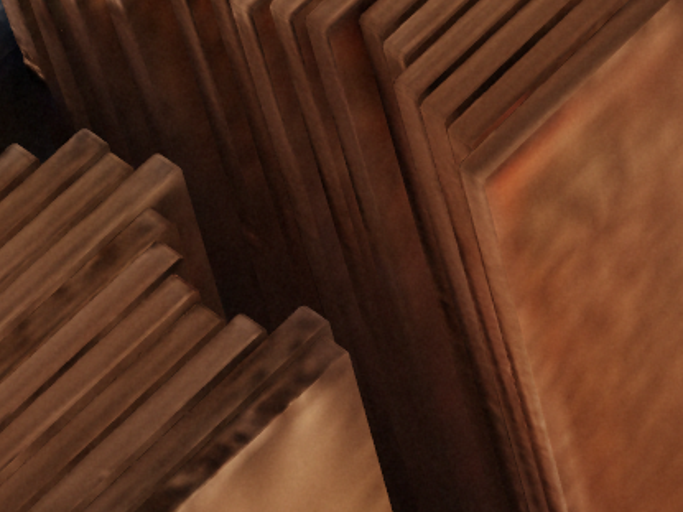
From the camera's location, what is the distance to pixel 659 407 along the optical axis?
112.1cm

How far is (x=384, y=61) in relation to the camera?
3.436ft

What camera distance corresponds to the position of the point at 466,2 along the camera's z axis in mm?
1042

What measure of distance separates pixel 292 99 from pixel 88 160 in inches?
2.34

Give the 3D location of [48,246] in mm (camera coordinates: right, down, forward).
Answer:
(-57, -2, 1017)

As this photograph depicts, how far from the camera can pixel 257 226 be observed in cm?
110.9

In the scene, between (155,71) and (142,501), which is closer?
(142,501)

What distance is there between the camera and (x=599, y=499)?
3.677ft

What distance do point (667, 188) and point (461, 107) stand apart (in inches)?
2.59

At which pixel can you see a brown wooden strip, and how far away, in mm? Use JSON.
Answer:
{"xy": [412, 38], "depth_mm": 1038}

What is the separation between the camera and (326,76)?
1.054 m

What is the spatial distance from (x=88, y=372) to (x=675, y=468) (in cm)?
18.6

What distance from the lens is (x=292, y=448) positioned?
1.006 m

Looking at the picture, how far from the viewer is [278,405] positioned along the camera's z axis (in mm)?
998

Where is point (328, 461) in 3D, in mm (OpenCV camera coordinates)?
(-3, 40, 1019)

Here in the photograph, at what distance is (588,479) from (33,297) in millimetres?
158
